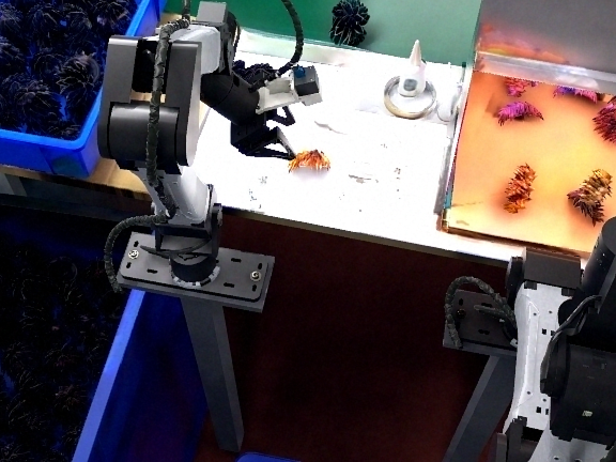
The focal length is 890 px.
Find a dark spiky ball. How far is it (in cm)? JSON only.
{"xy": [12, 22], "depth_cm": 139.4}
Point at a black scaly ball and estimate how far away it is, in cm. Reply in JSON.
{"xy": [80, 79], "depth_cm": 129.7}
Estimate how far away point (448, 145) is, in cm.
136.7
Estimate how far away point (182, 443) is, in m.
1.80
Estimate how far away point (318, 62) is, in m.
1.46
